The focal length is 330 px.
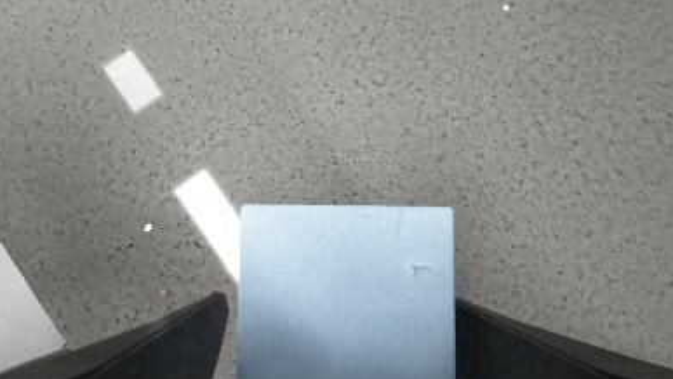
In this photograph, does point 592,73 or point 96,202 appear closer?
point 96,202

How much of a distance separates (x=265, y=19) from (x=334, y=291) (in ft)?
0.64

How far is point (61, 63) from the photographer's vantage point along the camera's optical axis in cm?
20.6

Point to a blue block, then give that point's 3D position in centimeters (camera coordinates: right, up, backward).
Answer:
[312,313], at (-0.7, -3.3, -8.1)

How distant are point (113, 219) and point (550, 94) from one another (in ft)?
0.91

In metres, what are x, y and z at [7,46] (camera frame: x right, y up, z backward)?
(-0.208, 0.087, -0.207)

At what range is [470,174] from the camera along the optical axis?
20.8 centimetres

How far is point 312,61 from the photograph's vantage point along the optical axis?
216 mm

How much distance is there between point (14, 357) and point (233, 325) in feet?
4.22

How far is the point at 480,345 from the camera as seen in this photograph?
0.08 meters

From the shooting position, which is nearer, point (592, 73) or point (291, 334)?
point (291, 334)

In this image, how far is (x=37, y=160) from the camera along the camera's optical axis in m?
0.19

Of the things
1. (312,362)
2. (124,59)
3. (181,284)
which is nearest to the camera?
(312,362)

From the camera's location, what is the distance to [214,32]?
8.51 inches

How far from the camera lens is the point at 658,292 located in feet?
0.66

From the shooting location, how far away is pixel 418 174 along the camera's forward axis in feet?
0.68

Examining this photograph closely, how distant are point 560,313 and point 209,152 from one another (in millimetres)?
230

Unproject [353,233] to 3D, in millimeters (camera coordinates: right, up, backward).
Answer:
(4, -13, -86)
